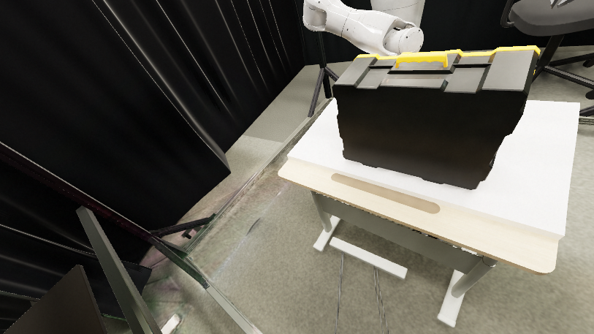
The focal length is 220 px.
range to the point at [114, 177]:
1.5 m.
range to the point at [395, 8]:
0.9 m.
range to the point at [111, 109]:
1.4 m.
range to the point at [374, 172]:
0.8 m.
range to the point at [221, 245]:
1.6 m.
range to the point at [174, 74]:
1.8 m.
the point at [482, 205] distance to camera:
0.6 m.
